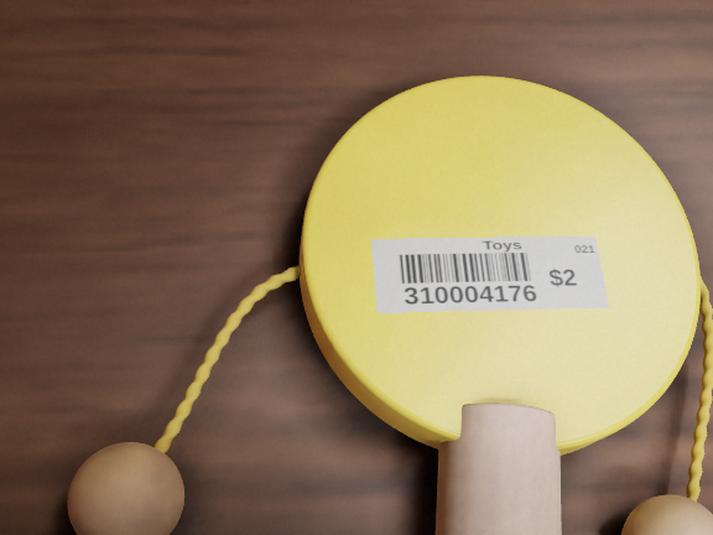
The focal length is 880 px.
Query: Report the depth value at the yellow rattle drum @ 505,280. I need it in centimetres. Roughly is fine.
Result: 10 centimetres.
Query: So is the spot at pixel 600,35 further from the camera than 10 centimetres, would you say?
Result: Yes.
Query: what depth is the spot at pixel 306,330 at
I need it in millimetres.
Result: 110 millimetres.
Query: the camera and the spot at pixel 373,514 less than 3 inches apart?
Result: No.
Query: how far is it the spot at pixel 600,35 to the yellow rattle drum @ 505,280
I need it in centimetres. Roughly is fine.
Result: 5 centimetres.
